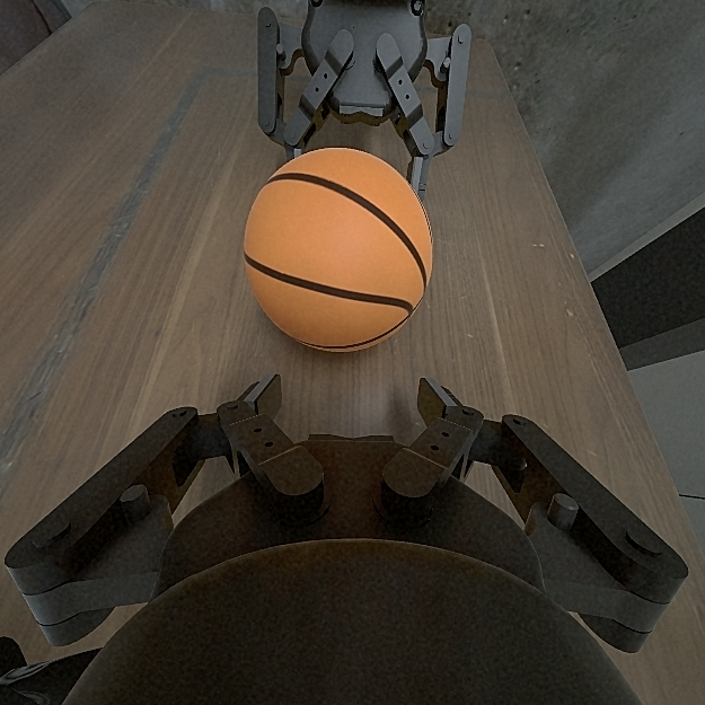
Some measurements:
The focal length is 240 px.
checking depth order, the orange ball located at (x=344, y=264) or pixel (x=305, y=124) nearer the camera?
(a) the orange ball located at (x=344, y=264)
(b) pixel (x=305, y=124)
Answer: (a) the orange ball located at (x=344, y=264)
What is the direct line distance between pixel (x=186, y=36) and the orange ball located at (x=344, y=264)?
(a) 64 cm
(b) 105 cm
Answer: (a) 64 cm
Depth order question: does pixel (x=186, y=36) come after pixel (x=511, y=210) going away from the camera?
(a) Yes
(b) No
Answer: (a) Yes
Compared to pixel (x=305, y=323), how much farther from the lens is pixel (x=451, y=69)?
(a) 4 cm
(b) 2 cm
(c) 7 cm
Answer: (a) 4 cm
